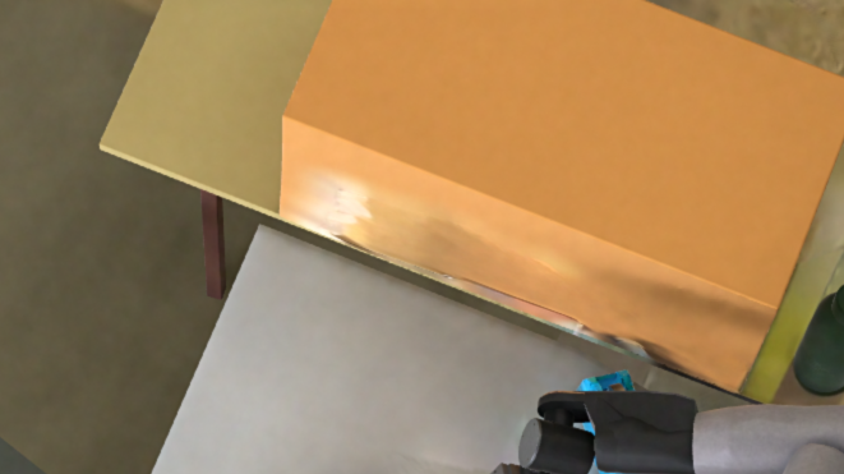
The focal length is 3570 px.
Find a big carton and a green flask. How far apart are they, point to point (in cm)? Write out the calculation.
Big carton: pixel (590, 136), depth ~ 417.3 cm
Green flask: pixel (815, 366), depth ~ 439.7 cm
Offset in the image plane ~ 38.8 cm
Depth offset = 439.7 - 417.3 = 22.4 cm
Distance = sqrt(offset in the image plane**2 + depth offset**2) = sqrt(38.8**2 + 22.4**2) = 44.8 cm
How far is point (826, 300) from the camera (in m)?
4.28
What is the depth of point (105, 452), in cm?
515.4
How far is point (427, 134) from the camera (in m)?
4.17
